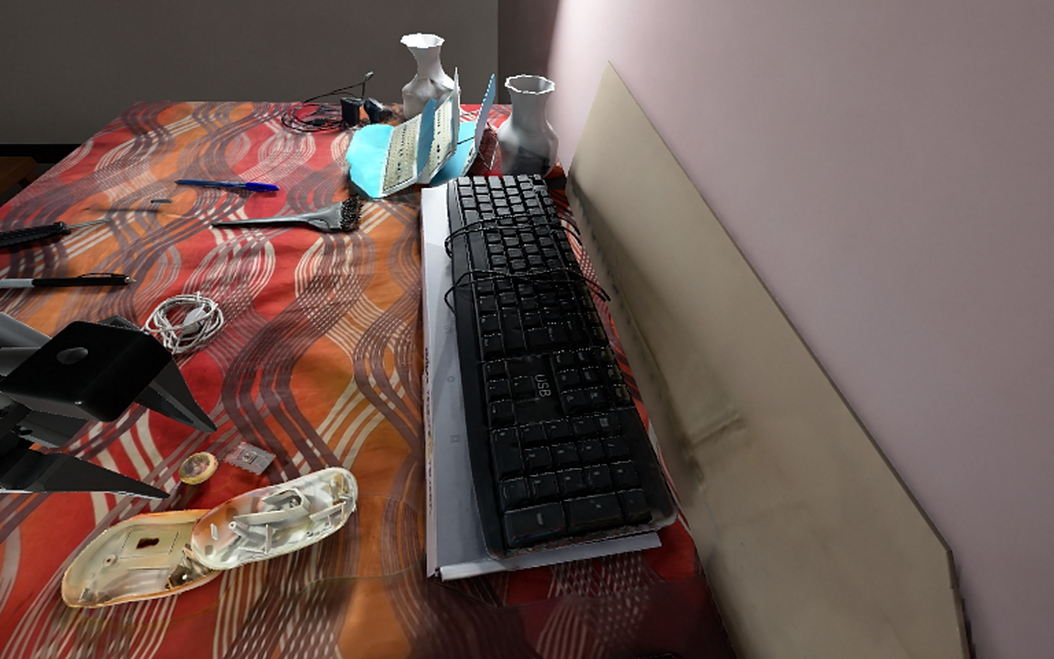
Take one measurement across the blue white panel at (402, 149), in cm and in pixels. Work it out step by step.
True size ≈ 13.9 cm
Opposite edges: (350, 171), (434, 136)
Size in the image = √((434 − 350)² + (171 − 136)²) = 91 px
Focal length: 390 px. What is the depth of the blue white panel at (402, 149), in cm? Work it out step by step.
Distance = focal length × true size ÷ size in the image = 390 × 13.9 ÷ 91 = 59.6 cm
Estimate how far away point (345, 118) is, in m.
0.713
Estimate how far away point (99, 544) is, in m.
0.269
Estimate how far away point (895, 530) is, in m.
0.181
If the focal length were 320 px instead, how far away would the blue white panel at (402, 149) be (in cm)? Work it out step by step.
Distance = focal length × true size ÷ size in the image = 320 × 13.9 ÷ 91 = 48.9 cm
